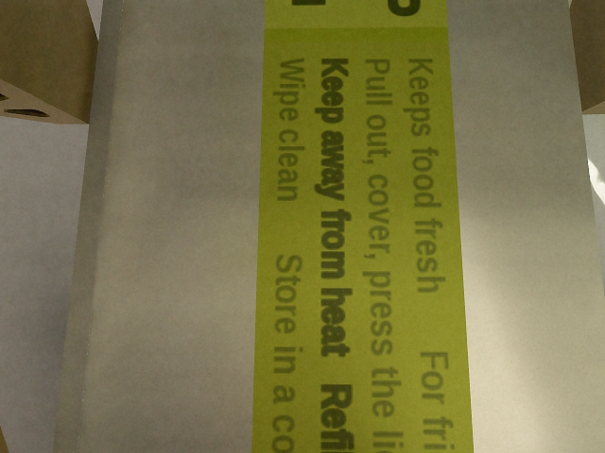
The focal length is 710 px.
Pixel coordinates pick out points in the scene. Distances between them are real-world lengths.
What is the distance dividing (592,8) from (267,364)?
0.244ft

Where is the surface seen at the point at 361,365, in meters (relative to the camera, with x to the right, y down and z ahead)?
(0.008, 0.018, 0.093)

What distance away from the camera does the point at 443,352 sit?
93 mm

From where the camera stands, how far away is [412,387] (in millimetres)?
92

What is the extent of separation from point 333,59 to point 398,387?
0.160 feet

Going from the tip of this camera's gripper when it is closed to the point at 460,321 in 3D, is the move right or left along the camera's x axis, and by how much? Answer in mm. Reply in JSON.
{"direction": "right", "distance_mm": 19}

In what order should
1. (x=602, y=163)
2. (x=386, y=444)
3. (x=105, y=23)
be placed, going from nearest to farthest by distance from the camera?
1. (x=386, y=444)
2. (x=105, y=23)
3. (x=602, y=163)

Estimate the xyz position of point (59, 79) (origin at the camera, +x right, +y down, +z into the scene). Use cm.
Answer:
(-3.7, -2.2, 10.8)

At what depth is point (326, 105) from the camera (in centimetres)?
10.5

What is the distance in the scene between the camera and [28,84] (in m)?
0.097

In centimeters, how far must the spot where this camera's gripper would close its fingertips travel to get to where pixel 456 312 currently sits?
2.4

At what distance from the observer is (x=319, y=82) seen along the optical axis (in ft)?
0.348

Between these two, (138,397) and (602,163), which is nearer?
(138,397)

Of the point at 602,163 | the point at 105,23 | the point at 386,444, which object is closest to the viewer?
the point at 386,444

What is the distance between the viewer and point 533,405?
0.299 ft

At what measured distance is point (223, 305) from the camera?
0.316ft

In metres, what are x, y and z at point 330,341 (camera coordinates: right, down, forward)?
(0.004, 0.015, 0.094)

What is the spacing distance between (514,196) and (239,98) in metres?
0.042

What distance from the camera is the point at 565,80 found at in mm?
105

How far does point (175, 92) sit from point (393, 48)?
0.033 meters

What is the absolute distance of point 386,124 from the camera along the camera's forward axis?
104 millimetres

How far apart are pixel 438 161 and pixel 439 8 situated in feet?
0.084

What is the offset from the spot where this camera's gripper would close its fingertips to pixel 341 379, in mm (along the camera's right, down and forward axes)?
(3, -8, -2)

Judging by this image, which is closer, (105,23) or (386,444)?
(386,444)

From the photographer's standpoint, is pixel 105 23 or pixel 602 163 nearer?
pixel 105 23
